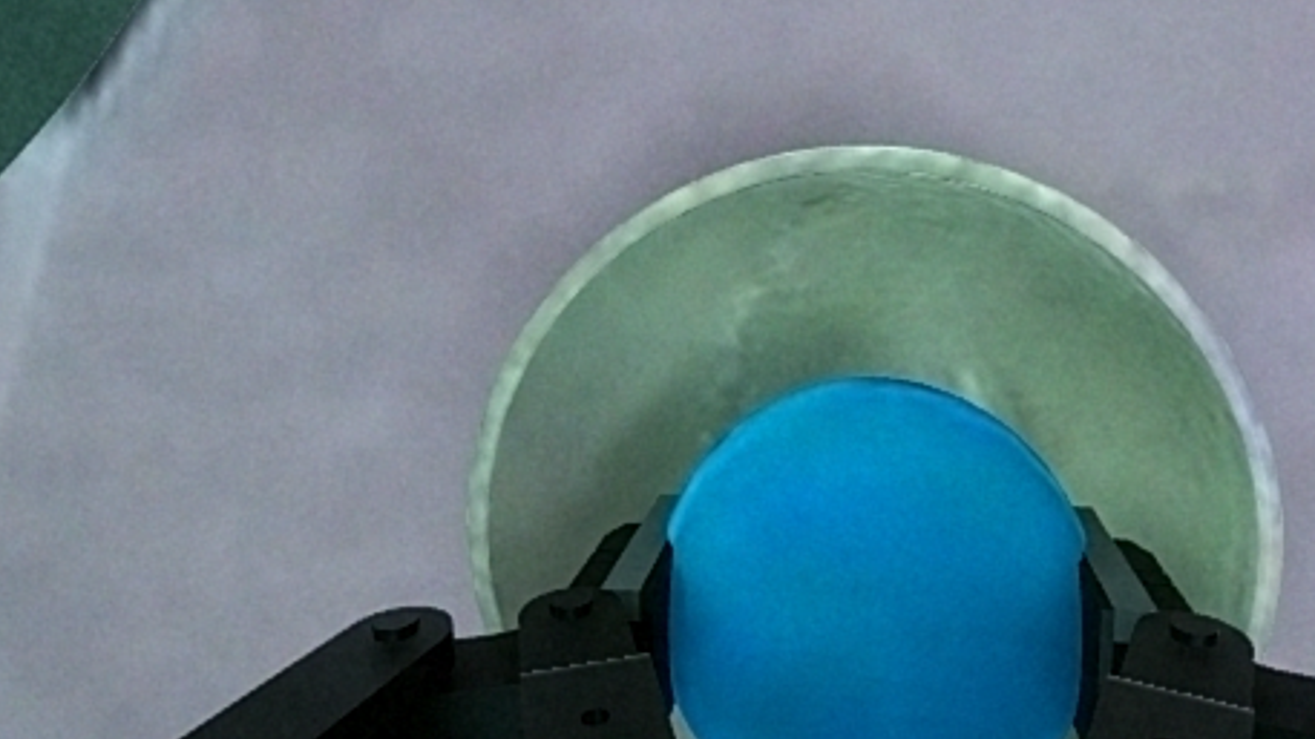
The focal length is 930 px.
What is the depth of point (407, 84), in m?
0.187
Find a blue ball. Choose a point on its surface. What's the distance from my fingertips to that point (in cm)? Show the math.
Where the fingertips would meet: pixel (871, 567), depth ≈ 14.7 cm
Blue ball: pixel (864, 579), depth ≈ 11.0 cm
Forward = object depth - fingertip depth = 11.0 - 14.7 = -3.7 cm
Right of the fingertips ≈ -0.4 cm
Down from the fingertips ≈ -0.9 cm
Total distance = √(forward² + right² + down²) = √((-3.7)² + (-0.4)² + (-0.9)²) = 3.8 cm
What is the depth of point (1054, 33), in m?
0.174
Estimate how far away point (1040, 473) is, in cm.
12.8
